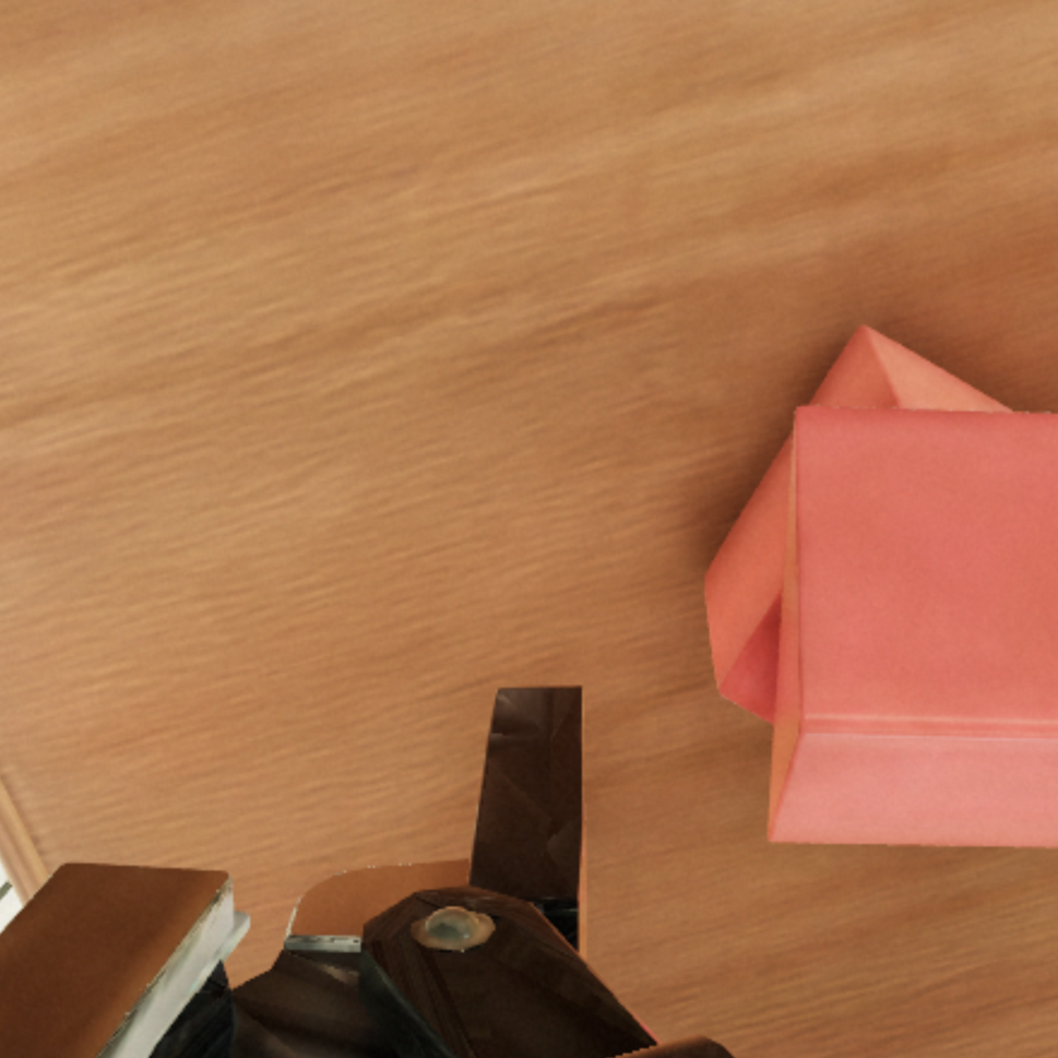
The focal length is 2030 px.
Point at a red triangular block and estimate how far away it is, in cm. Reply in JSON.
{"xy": [965, 535], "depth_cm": 16.0}
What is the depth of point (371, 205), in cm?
18.5
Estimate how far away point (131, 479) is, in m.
0.195
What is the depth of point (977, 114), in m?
0.184
